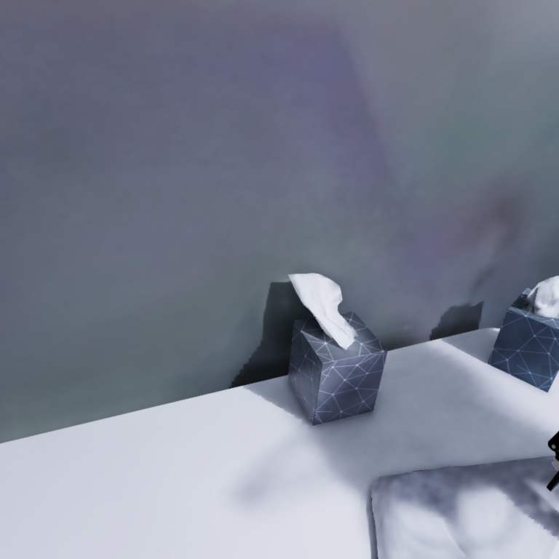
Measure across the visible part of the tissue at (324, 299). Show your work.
Physical size: about 12.3 cm
Opposite edges: (304, 273), (353, 337)
Size in pixels = sqrt((353 - 304)^2 + (337 - 273)^2) = 81 px
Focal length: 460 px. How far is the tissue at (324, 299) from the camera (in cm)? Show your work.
Distance from the camera = focal length * physical size / size in pixels = 460 * 12.3 / 81 = 69.9 cm
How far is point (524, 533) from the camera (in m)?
0.549
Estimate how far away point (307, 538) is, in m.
0.550
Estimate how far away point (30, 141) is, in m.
0.499
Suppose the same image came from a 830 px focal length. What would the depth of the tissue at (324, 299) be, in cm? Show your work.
Distance from the camera = focal length * physical size / size in pixels = 830 * 12.3 / 81 = 126.0 cm
